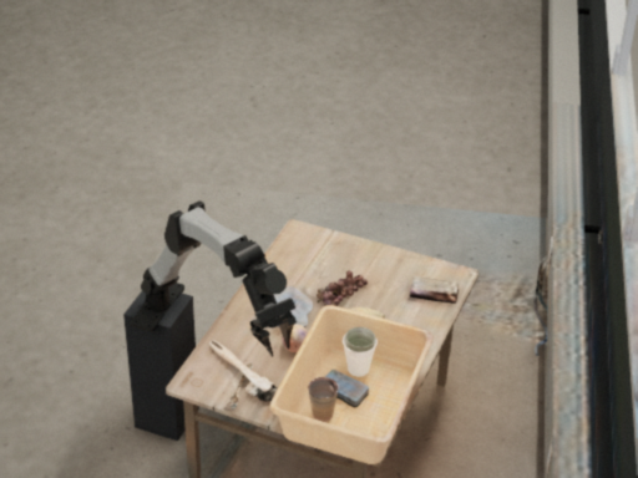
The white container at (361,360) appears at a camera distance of 332 centimeters.
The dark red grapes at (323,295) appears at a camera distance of 357 centimeters.
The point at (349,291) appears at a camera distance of 361 centimeters.
